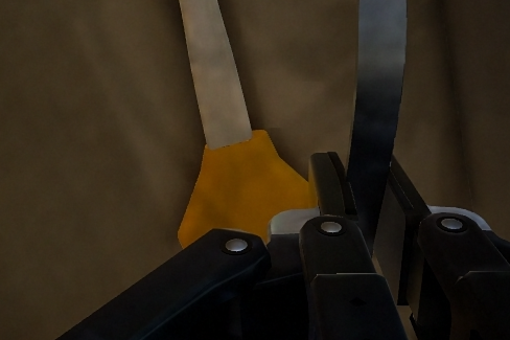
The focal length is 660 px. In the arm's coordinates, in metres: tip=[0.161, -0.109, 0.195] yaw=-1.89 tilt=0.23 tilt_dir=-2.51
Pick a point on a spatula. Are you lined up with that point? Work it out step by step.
Spatula: pixel (229, 172)
Where the gripper would land: (255, 42)
Gap right in the image ≈ -0.015 m
Gap up in the image ≈ -0.047 m
Image right, in the arm's axes = (cos(yaw), sin(yaw)) = (cos(-1.89), sin(-1.89)) = (-0.314, -0.949)
Image up, in the arm's axes = (-sin(yaw), cos(yaw)) = (0.949, -0.314)
Move = gap right * image right + gap up * image up = -0.015 * (-0.314, -0.949) + (-0.047) * (0.949, -0.314) = (-0.040, 0.029) m
New position = tip + move = (0.161, -0.109) + (-0.040, 0.029) = (0.121, -0.080) m
Length of the move = sqrt((-0.040)^2 + 0.029^2) = 0.049 m
Lined up (within 0.02 m)? 0.049 >= 0.02, so no
